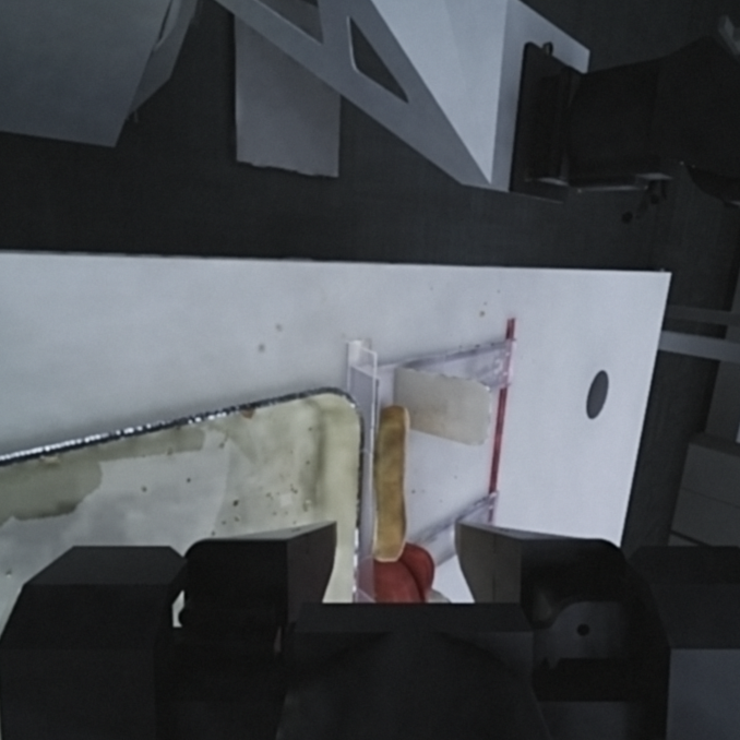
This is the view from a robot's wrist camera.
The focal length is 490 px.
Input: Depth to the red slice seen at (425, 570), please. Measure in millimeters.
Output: 288 millimeters
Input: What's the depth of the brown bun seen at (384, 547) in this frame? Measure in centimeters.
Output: 24.7 centimeters
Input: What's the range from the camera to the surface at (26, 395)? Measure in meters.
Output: 0.174 meters
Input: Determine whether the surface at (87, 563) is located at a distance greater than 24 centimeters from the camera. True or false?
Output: False
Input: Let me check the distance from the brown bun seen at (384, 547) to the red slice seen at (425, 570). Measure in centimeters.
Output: 5.5 centimeters
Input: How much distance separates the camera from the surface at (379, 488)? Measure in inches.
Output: 9.4 inches
